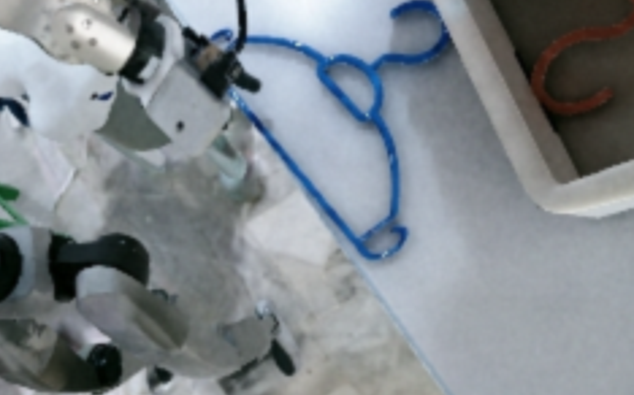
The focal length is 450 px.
Input: Estimate the camera's range to the spot at pixel (627, 133).
A: 16.9in
B: 29.8in
C: 9.6in
Output: A
Input: closest to cam between the spot at pixel (207, 90) and the spot at pixel (4, 252)?
A: the spot at pixel (4, 252)
B: the spot at pixel (207, 90)
Output: B
Input: With the spot at pixel (581, 185) as zero, what's the depth of the spot at pixel (66, 112)?
A: 36.7in
B: 17.0in
Output: B
Input: Estimate the distance from the camera to the spot at pixel (608, 101).
A: 17.3in
B: 24.4in
Output: A
Input: From where this photo was taken, how far away is the spot at pixel (161, 380)?
A: 24.0in
B: 81.1in
C: 44.1in
D: 149.2in
Output: C
Input: In three-dimensional space, how far apart are the spot at pixel (207, 90) and the spot at pixel (4, 252)?
A: 13.9in
B: 7.1in
Output: A
